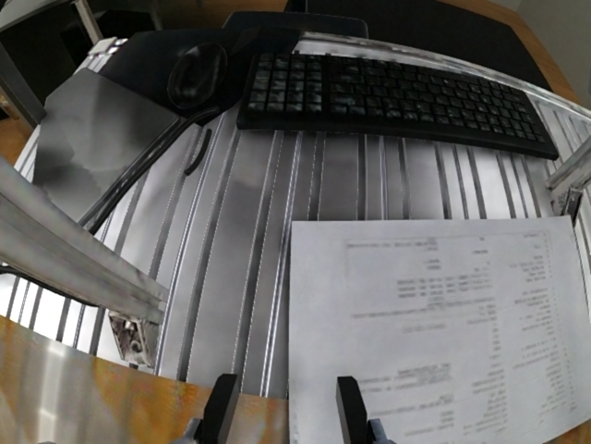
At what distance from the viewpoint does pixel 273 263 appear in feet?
0.757

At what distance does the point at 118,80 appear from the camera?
326 millimetres

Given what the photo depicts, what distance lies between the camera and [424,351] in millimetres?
198

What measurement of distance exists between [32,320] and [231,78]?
329 millimetres

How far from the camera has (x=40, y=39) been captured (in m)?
0.935

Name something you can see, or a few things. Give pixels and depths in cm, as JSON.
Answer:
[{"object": "black keyboard", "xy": [382, 98], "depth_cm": 28.6}, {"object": "black computer mouse", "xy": [193, 79], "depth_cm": 27.6}]

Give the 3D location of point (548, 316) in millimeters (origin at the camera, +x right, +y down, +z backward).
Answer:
(230, 86, -204)

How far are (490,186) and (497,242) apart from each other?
6.8cm

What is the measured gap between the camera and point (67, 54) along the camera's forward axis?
117.8cm

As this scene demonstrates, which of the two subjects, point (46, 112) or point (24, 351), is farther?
point (46, 112)

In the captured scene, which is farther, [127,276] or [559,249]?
[559,249]

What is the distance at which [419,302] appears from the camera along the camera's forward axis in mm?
214

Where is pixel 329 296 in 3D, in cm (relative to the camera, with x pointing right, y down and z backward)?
(2.4, 5.4, -21.6)

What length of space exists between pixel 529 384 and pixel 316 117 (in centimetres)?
30.2

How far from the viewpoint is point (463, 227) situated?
0.774ft

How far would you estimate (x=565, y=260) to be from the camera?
22.3 cm

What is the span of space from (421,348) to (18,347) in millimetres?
350

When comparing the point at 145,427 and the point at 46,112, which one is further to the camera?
the point at 46,112
